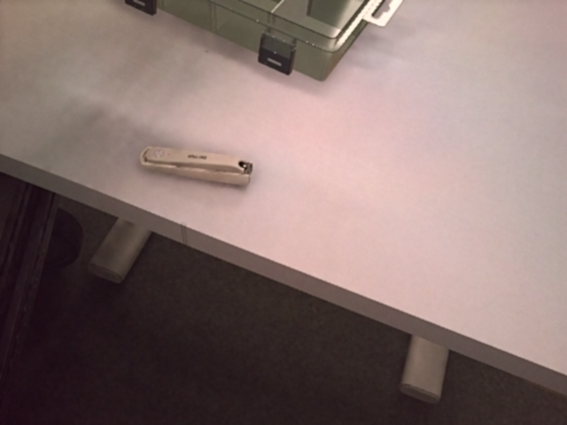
What depth does the camera see the point at [251, 283] at? Round it. 101cm
How much farther away does the point at [195, 27] sit than the point at [447, 273]? Round it. 10cm
From where this photo was taken, how far away is the point at [420, 276]? Round it. 31cm
Camera distance of the point at [165, 29]? Round it. 41cm
Please tell me whether the point at [47, 133] or the point at [229, 266] is farther from the camera. the point at [229, 266]
